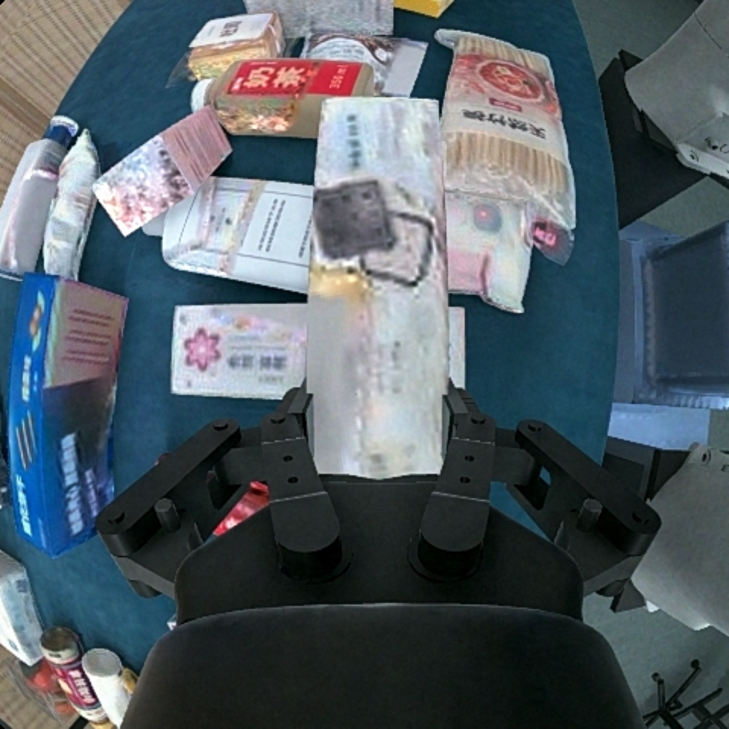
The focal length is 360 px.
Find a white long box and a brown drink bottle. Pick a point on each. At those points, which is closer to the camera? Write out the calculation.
White long box: at (397, 149), depth ≈ 13.6 cm
Brown drink bottle: at (255, 107), depth ≈ 21.7 cm
Depths: 13.6 < 21.7
Closer to the camera: white long box
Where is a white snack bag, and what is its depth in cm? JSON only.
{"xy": [72, 213], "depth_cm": 23.1}
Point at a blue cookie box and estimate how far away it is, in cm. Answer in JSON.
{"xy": [76, 416], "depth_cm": 20.7}
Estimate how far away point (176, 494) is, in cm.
7.8
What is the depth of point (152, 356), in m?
0.259
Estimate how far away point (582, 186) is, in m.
0.268
